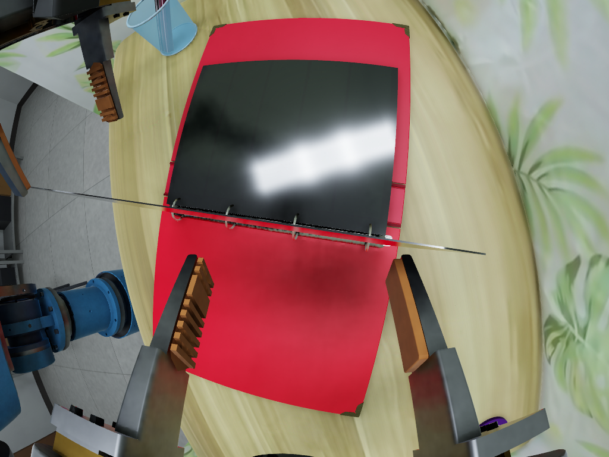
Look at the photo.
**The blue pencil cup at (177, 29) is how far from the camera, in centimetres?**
Approximately 31.5 centimeters.

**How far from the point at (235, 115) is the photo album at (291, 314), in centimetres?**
Approximately 26.1 centimeters.

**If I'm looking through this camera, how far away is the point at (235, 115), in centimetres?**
Approximately 31.5 centimeters.

